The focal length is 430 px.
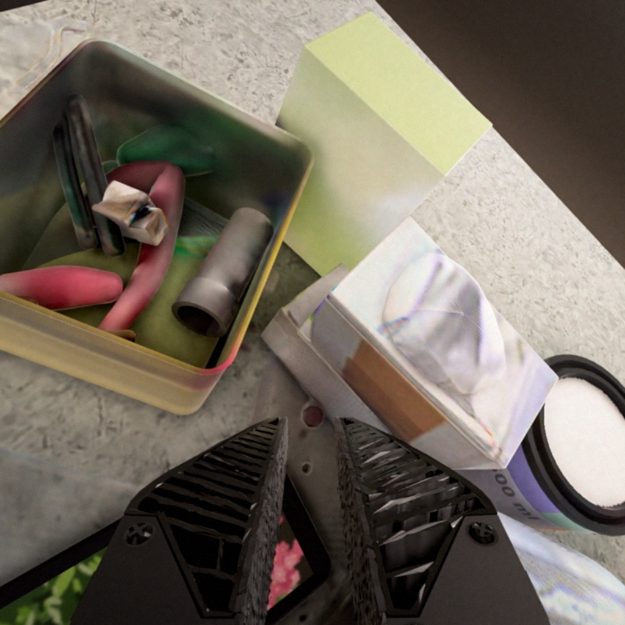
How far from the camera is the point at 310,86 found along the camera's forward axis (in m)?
0.21

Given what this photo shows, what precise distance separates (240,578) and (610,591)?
0.21 metres

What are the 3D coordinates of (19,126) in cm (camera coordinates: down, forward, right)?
(-7.7, 17.8, -12.1)

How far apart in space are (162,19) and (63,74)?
204 millimetres

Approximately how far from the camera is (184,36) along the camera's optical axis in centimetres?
34.9

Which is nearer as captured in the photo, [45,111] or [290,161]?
[45,111]

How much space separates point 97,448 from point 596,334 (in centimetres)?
40.5

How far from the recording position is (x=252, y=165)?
0.24m

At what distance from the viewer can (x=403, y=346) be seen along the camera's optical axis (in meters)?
0.17

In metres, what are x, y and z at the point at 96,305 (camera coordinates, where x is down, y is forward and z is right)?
(-0.003, 0.208, -0.105)

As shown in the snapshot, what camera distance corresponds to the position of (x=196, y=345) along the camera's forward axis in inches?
8.85

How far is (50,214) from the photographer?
0.24 metres

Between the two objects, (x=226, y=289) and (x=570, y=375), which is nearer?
(x=226, y=289)

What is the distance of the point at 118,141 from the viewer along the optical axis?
25.7 cm

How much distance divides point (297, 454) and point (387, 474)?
0.546 ft

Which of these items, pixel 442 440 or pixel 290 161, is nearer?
pixel 442 440

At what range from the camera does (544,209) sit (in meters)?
0.43
